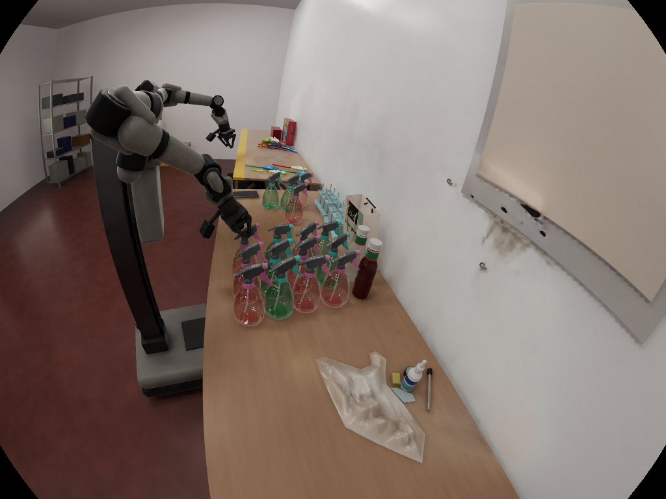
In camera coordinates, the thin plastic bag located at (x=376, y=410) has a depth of 51.6 centimetres.
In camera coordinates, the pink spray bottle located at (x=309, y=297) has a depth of 74.1 centimetres.
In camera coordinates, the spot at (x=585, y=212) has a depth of 31.6 centimetres.
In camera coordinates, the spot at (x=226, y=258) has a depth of 92.9 centimetres.
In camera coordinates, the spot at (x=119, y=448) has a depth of 70.8 centimetres.
